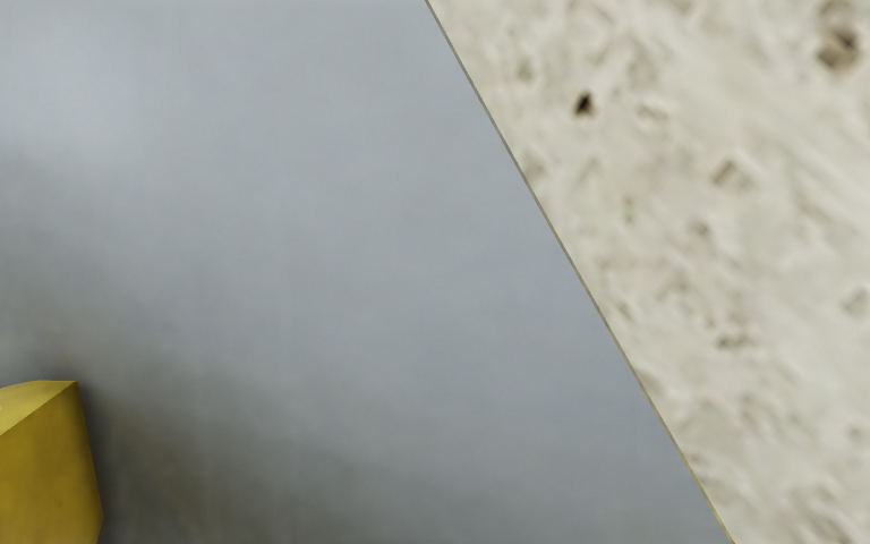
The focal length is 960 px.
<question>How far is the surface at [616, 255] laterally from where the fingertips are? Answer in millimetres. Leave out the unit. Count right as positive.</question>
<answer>+19</answer>
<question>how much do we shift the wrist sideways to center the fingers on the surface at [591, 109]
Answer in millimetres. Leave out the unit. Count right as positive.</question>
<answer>+14</answer>
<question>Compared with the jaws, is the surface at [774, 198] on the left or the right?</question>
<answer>right</answer>
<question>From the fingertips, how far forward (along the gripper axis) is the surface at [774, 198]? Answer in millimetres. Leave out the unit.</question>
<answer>35</answer>
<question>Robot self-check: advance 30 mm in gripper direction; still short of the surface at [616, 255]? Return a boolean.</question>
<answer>true</answer>
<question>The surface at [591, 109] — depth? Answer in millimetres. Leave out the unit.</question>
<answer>133</answer>
